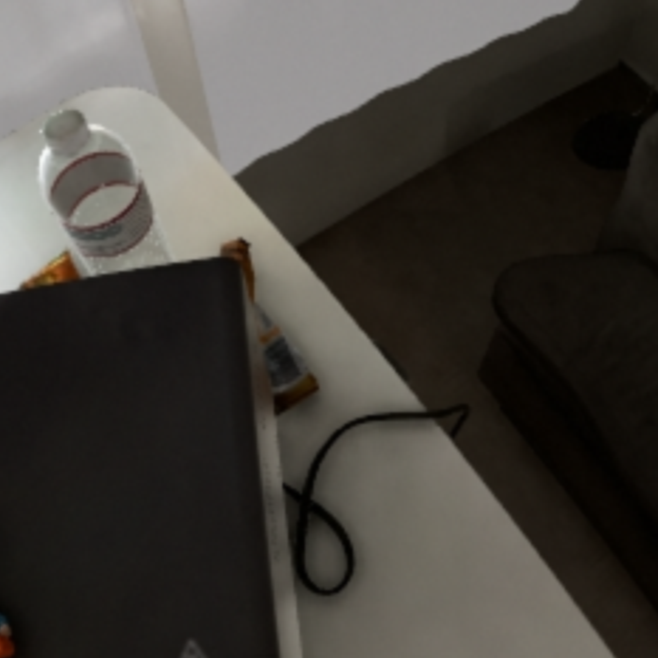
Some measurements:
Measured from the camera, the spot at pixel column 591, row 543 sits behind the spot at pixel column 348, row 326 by 0.6 meters.
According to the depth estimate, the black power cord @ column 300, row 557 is 0.5 meters from the camera.
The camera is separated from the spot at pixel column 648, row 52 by 1.6 meters.
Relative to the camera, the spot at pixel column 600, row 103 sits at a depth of 1.7 meters.
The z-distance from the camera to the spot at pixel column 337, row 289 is 1.4 meters.
